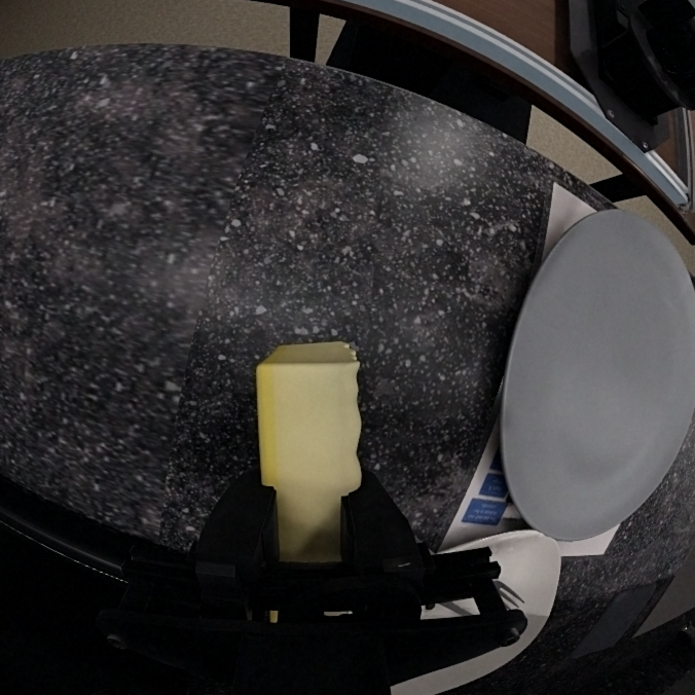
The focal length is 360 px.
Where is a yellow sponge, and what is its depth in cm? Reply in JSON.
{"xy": [293, 397], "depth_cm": 9.8}
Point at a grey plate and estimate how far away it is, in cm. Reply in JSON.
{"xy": [627, 303], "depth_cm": 20.3}
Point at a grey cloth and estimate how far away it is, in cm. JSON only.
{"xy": [621, 617], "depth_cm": 27.5}
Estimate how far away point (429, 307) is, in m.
0.20
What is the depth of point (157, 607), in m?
0.18
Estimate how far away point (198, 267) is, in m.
0.19
